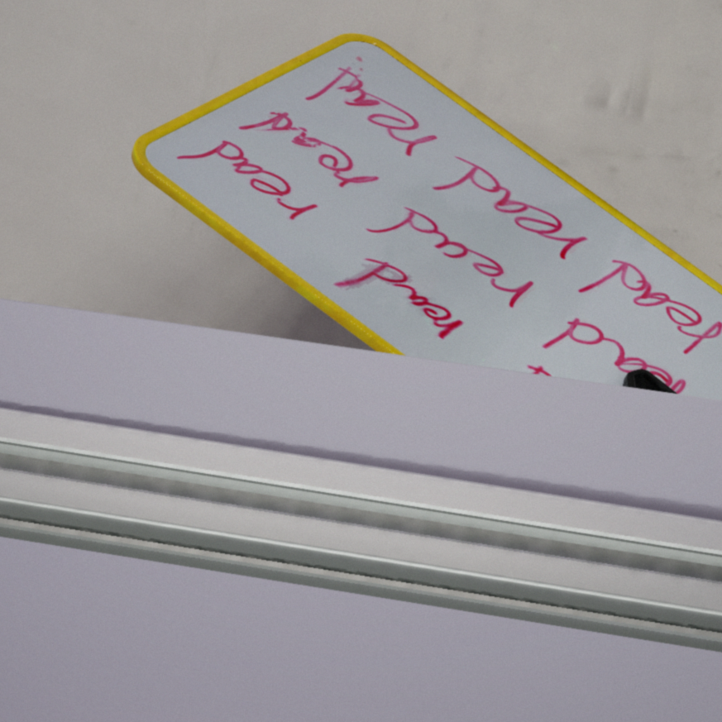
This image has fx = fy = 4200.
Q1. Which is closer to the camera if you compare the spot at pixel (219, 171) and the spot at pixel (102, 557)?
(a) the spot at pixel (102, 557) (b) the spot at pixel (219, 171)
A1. (a) the spot at pixel (102, 557)

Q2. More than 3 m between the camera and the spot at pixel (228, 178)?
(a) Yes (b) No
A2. (b) No

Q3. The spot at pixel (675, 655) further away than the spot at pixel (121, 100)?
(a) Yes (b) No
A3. (b) No

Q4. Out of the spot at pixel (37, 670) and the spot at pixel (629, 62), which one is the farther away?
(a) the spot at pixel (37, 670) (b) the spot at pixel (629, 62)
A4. (b) the spot at pixel (629, 62)

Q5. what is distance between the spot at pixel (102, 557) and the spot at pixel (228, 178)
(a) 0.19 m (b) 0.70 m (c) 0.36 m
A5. (b) 0.70 m

